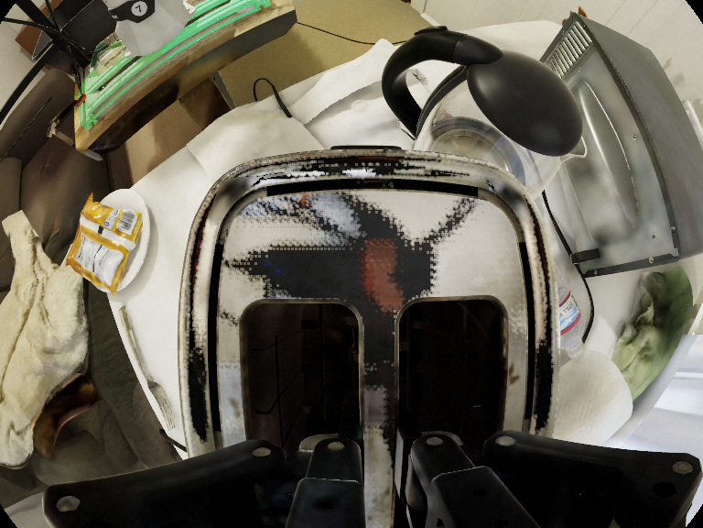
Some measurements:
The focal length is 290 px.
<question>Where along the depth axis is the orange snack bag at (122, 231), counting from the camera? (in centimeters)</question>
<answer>around 36.4 centimeters</answer>
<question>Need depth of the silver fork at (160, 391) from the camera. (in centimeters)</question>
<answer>around 34.5 centimeters</answer>
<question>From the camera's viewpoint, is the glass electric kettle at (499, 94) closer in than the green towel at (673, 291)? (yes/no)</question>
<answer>yes</answer>
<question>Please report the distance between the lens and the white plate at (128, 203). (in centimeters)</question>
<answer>around 38.0 centimeters</answer>
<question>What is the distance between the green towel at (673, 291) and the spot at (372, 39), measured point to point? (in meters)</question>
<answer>around 1.690 meters</answer>
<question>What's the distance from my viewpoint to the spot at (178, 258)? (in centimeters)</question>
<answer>around 37.4 centimeters</answer>
